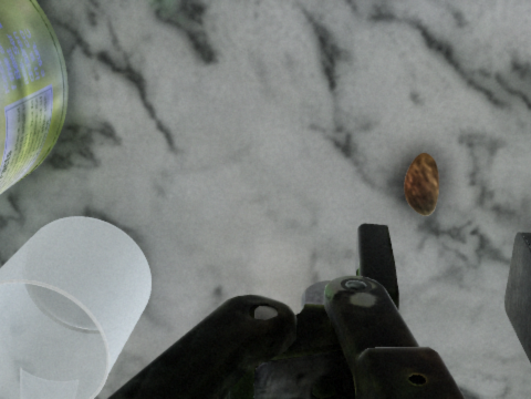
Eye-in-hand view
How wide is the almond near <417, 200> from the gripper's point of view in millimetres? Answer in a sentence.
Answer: The width of the almond near <417, 200> is 11 millimeters.
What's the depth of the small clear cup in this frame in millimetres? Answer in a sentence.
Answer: The camera is separated from the small clear cup by 202 millimeters.
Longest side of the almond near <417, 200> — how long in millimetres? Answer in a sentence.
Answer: The physical length of the almond near <417, 200> comes to roughly 20 millimeters.
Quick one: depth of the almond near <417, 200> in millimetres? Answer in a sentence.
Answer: The range from the camera to the almond near <417, 200> is 223 millimeters.
